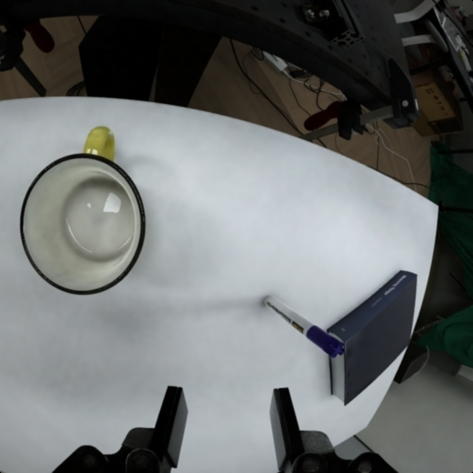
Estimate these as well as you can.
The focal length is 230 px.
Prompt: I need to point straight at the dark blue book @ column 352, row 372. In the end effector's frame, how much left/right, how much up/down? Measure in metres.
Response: Shift 0.214 metres right and 0.212 metres down.

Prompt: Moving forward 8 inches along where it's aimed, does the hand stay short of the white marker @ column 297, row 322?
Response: no

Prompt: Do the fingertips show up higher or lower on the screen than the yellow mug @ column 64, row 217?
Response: The fingertips are lower in the picture.

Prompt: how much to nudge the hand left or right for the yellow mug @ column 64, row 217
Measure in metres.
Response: It comes to 0.164 metres left.

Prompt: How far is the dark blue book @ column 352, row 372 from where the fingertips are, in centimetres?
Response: 35.9 centimetres, roughly.

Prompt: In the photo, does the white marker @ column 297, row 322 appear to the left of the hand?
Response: no

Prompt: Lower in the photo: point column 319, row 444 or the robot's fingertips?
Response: In the photo, point column 319, row 444 appears lower than the robot's fingertips.

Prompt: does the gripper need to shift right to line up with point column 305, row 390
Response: yes

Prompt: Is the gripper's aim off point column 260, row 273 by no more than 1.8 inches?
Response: yes

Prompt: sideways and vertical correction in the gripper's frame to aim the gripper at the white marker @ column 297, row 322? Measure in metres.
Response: You'd move 0.065 metres right and 0.034 metres down.

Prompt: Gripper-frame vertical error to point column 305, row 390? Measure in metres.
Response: It's 0.261 metres down.

